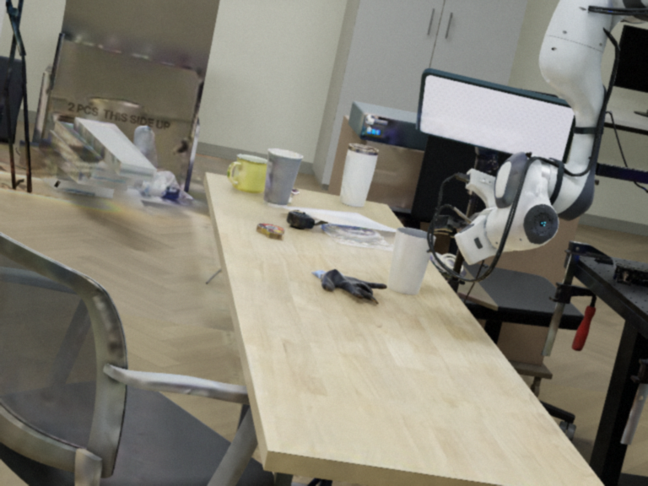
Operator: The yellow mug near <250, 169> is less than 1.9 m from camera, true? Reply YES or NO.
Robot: NO.
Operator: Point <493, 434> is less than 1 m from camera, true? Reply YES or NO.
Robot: NO.
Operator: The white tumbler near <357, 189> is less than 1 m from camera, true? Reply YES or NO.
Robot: NO.
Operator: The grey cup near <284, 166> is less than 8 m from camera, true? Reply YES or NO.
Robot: YES.
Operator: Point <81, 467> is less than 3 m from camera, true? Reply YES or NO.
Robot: YES.
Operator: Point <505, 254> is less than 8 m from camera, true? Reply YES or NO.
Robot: YES.
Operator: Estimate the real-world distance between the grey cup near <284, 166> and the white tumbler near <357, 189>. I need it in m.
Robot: 0.3 m.
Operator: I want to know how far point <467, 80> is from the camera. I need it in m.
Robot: 3.0 m.
